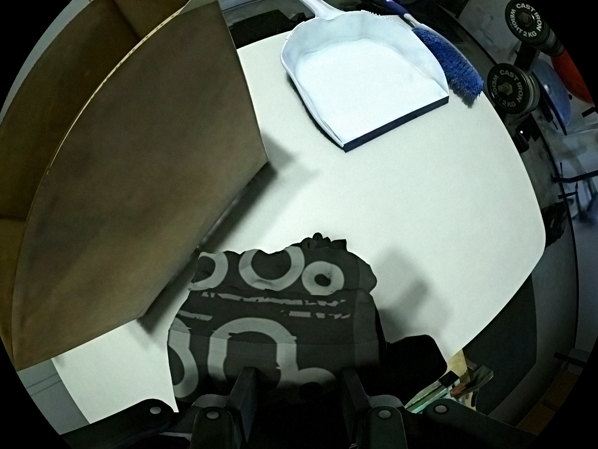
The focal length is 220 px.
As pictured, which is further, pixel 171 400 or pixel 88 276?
pixel 171 400

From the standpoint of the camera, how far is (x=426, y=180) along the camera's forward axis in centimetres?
26.1

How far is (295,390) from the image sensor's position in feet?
0.265

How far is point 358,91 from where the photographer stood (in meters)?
0.269

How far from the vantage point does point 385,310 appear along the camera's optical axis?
246 mm

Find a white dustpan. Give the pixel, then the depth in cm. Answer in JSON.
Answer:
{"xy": [334, 56], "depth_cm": 27.6}

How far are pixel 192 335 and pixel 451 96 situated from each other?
464 mm

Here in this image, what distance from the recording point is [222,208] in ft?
0.772

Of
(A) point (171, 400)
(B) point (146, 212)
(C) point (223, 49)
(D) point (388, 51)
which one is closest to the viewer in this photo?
(C) point (223, 49)

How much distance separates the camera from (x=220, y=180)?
0.606 ft

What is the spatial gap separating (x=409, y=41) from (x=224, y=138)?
36.8 cm

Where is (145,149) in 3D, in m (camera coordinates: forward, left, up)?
(0.084, 0.075, 0.036)

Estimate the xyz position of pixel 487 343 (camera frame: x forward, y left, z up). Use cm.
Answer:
(104.8, -141.8, -90.0)

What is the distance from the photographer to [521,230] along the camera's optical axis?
10.01 inches

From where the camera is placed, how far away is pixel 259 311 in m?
0.104

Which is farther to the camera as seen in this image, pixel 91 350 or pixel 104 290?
pixel 91 350

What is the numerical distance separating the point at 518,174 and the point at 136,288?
615 mm

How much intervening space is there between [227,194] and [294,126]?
0.419 feet
